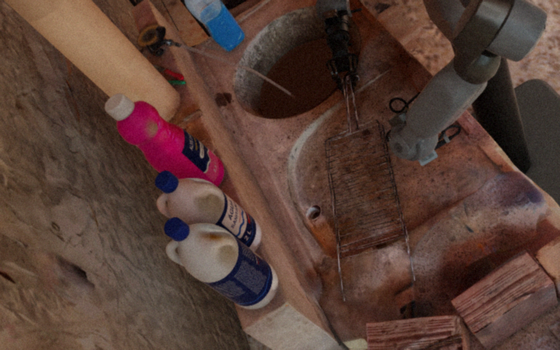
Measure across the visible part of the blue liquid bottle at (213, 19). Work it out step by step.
True size ≈ 9.3 cm
Edges: (205, 27), (227, 9)
Size in the image = √((227 − 205)² + (27 − 9)²) = 28 px
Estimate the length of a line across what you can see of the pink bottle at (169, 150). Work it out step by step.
True size ≈ 10.8 cm
Edges: (155, 169), (185, 130)
Size in the image = √((185 − 155)² + (169 − 130)²) = 49 px
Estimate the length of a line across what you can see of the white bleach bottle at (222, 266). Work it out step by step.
True size ≈ 9.9 cm
Edges: (208, 286), (242, 242)
Size in the image = √((242 − 208)² + (286 − 242)²) = 56 px
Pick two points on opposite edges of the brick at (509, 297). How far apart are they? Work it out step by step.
True size ≈ 17.9 cm
Edges: (468, 327), (545, 272)
Size in the image = √((545 − 468)² + (327 − 272)²) = 95 px
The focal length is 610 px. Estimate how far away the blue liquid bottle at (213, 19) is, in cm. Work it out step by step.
Distance = focal length × true size / size in the image = 610 × 9.3 / 28 = 202.6 cm
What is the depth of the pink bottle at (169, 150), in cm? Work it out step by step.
Distance = focal length × true size / size in the image = 610 × 10.8 / 49 = 134.4 cm
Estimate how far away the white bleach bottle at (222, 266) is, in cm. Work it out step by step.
Distance = focal length × true size / size in the image = 610 × 9.9 / 56 = 107.8 cm
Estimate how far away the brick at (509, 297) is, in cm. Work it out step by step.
Distance = focal length × true size / size in the image = 610 × 17.9 / 95 = 114.9 cm
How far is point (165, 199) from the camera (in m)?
1.133
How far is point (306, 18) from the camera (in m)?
2.048
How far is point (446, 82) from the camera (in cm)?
106.2
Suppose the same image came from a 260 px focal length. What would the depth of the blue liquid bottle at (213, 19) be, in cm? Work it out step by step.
Distance = focal length × true size / size in the image = 260 × 9.3 / 28 = 86.4 cm
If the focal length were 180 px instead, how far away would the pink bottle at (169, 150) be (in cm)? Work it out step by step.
Distance = focal length × true size / size in the image = 180 × 10.8 / 49 = 39.7 cm
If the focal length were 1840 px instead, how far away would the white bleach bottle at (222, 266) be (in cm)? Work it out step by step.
Distance = focal length × true size / size in the image = 1840 × 9.9 / 56 = 325.3 cm
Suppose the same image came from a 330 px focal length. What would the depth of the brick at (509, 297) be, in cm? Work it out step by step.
Distance = focal length × true size / size in the image = 330 × 17.9 / 95 = 62.2 cm
